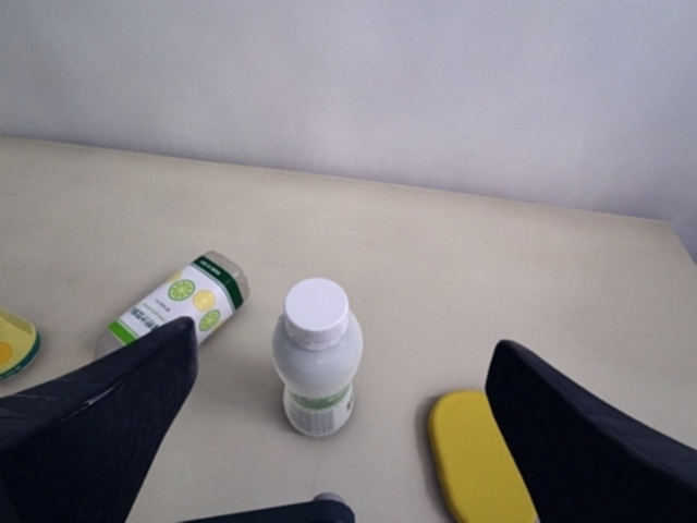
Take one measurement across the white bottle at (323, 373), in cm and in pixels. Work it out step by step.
Physical size ≈ 5.2 cm
Edge pixels: (278, 375), (355, 372)
Size in the image = √((355 − 278)² + (375 − 372)²) = 77 px
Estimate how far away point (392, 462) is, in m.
0.315
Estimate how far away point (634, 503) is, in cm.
6.4
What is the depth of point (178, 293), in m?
0.347
